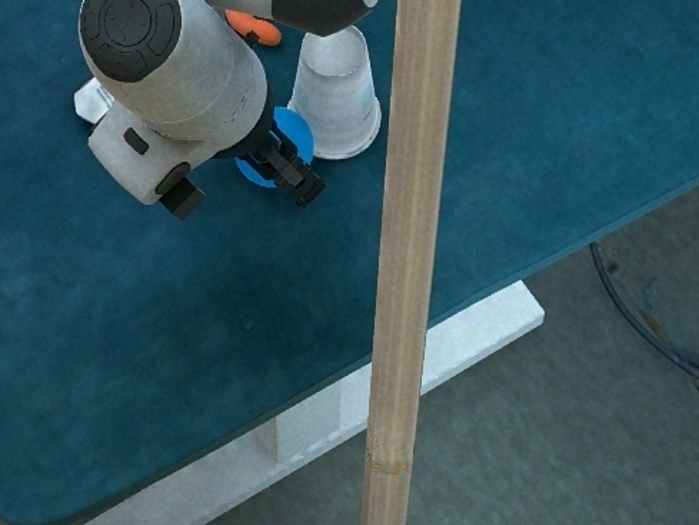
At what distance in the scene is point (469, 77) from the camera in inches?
73.28

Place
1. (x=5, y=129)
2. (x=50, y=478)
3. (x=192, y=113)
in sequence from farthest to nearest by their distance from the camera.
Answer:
(x=5, y=129)
(x=50, y=478)
(x=192, y=113)

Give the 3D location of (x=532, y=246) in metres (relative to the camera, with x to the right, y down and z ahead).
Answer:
(0.142, -0.012, 1.797)

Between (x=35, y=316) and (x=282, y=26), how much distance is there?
1.049ft

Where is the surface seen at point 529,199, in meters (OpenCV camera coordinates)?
(0.142, -0.049, 1.815)

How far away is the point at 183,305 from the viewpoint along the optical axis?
5.816 feet

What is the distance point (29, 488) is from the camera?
1.708m

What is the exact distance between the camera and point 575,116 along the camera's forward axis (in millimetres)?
1847

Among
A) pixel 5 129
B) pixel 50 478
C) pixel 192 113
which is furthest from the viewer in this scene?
pixel 5 129

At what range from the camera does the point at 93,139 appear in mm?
1616

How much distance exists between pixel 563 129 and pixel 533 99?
3.6 centimetres

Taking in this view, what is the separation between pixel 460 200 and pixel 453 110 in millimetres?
81

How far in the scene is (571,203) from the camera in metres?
1.813

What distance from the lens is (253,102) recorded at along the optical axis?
159.2cm

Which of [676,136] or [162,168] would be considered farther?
[676,136]

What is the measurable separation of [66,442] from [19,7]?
38.4cm

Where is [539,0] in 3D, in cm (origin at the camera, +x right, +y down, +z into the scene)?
(15.6, -21.4, 189.3)

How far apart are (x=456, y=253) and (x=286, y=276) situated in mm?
133

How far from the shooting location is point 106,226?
5.909 ft

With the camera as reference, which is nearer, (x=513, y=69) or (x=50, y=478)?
(x=50, y=478)

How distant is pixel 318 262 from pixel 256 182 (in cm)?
7.8

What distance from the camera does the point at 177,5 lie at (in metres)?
1.456

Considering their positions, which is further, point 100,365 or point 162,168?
point 100,365
